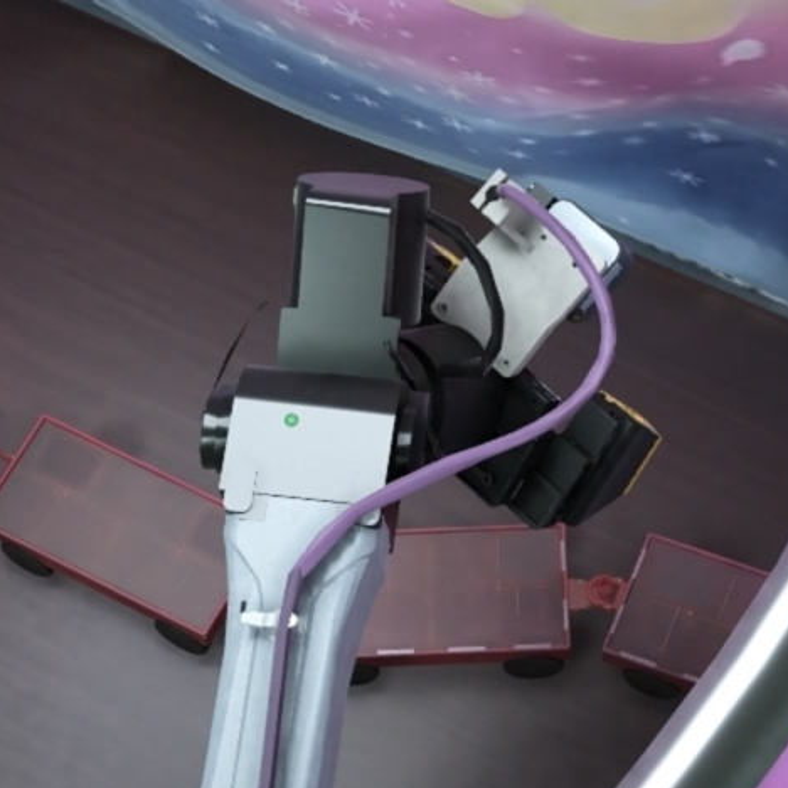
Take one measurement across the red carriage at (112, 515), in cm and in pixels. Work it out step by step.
Actual span ≈ 7.6 cm
Endpoints: (79, 582), (140, 461)
Span in the image = √((140 - 79)² + (582 - 461)²) = 136 px
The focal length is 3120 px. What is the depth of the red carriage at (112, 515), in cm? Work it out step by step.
Depth = focal length × actual span / span in the image = 3120 × 7.6 / 136 = 174.4 cm
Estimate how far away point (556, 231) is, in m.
1.306
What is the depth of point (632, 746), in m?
1.681
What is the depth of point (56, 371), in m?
1.799
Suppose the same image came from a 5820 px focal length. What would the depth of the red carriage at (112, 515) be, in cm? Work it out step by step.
Depth = focal length × actual span / span in the image = 5820 × 7.6 / 136 = 325.2 cm
